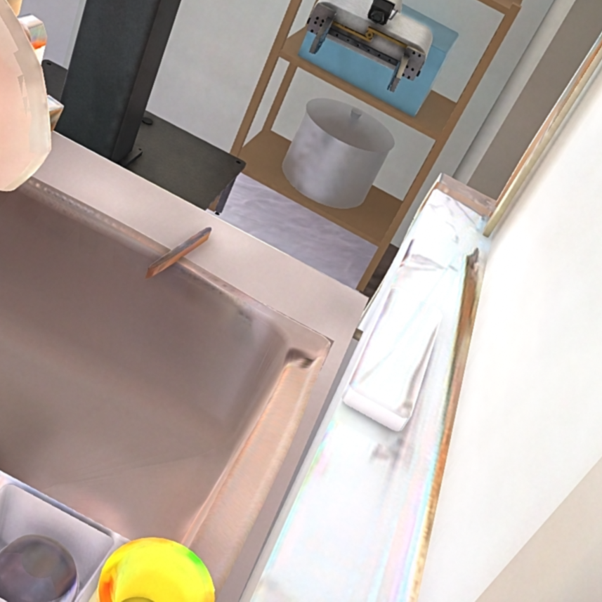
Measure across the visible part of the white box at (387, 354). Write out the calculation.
Actual size ~ 5.5 cm
Opposite edges: (364, 344), (424, 371)
Size in pixels = sqrt((424 - 364)**2 + (371 - 344)**2) = 66 px
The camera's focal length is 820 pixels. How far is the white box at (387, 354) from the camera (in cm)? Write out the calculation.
Distance = focal length * actual size / size in pixels = 820 * 5.5 / 66 = 68.3 cm
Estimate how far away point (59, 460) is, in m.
0.77
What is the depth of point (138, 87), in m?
1.68
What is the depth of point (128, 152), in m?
1.82
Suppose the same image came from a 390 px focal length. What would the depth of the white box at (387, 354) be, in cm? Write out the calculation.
Distance = focal length * actual size / size in pixels = 390 * 5.5 / 66 = 32.5 cm
